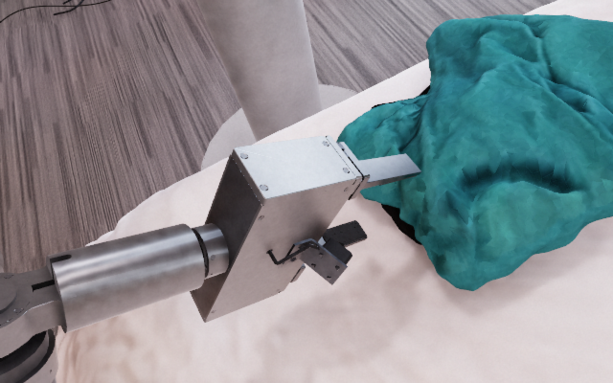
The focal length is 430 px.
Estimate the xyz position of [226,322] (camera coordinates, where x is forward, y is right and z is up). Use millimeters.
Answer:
(518, -97, -158)

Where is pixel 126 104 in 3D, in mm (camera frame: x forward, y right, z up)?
(1681, -703, 339)

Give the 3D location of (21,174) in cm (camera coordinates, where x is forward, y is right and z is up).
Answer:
(157.9, -104.8, 6.2)

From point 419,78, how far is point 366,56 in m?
1.024

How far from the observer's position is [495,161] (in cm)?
41.5

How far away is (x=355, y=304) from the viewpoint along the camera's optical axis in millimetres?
505

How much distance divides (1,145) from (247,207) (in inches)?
72.29

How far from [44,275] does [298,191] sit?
0.515 feet

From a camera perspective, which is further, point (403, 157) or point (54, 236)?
point (54, 236)

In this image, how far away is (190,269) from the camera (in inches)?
10.93

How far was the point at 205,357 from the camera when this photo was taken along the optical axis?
499mm

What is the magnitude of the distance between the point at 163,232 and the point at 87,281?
0.182 feet

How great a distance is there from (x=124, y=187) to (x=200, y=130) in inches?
12.76

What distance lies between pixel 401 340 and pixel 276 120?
18.59 inches

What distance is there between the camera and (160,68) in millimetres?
1761

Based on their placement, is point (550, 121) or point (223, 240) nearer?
point (223, 240)

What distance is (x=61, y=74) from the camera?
1849mm

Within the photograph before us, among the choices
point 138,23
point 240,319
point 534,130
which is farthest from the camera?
point 138,23

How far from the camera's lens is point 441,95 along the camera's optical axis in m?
0.503

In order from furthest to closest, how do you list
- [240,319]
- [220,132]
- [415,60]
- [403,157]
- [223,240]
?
[415,60], [220,132], [240,319], [403,157], [223,240]

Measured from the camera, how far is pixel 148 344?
0.525 metres

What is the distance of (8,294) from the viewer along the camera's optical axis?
0.231 metres

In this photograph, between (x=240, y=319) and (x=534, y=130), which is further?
(x=240, y=319)
